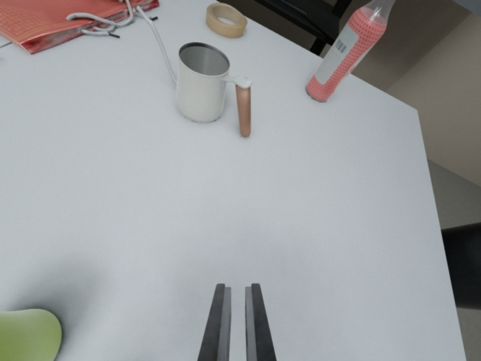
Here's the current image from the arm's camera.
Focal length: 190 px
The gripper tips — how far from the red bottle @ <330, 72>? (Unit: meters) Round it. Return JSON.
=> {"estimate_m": 0.44}
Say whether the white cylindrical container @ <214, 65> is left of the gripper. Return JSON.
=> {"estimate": true}
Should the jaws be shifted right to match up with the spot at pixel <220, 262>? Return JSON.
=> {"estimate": false}
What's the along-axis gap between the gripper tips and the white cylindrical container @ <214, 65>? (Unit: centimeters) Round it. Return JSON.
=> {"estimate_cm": 25}
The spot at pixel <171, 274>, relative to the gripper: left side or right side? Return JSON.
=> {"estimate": "left"}
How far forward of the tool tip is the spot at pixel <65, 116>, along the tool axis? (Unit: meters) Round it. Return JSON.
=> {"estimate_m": 0.19}
